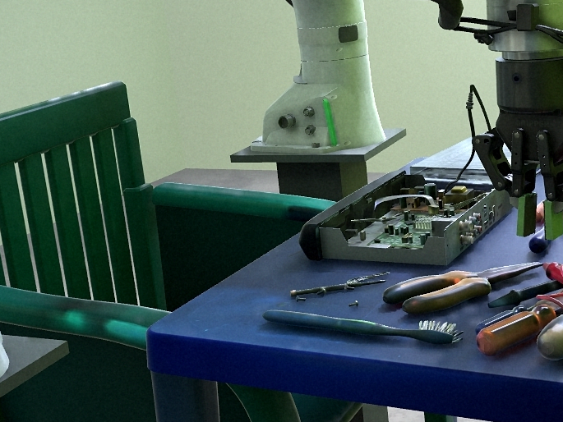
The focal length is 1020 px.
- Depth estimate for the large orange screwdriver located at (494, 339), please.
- 0.83 metres.
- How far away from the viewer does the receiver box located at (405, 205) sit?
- 1.28 metres.
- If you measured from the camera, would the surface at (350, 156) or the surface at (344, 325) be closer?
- The surface at (344, 325).
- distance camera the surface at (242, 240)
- 1.62 metres.
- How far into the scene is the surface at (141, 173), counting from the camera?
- 1.66 metres.
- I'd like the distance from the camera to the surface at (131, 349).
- 1.21 metres.
